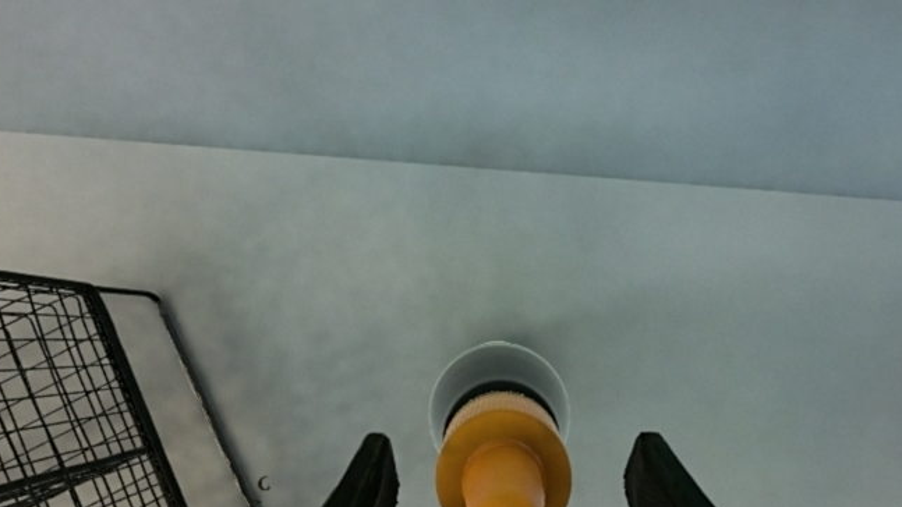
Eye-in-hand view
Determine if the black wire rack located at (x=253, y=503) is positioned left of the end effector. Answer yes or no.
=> yes
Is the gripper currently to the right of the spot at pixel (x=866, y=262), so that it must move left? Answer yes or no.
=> no
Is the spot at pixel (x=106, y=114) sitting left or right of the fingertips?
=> left
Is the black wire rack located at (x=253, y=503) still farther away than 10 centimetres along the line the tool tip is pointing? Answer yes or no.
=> no
